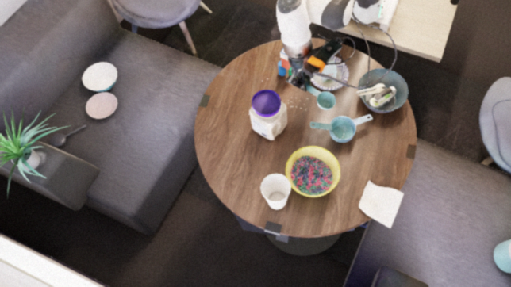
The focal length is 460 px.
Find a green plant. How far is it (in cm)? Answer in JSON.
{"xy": [24, 161], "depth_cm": 180.2}
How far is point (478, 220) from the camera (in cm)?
213.8
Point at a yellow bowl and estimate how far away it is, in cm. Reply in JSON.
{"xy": [336, 171], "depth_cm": 149.3}
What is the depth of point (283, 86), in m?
1.697
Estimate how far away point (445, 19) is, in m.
2.183
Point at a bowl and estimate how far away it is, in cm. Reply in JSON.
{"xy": [97, 79], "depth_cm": 246.2}
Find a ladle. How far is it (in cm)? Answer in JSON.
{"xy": [60, 140], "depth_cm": 226.2}
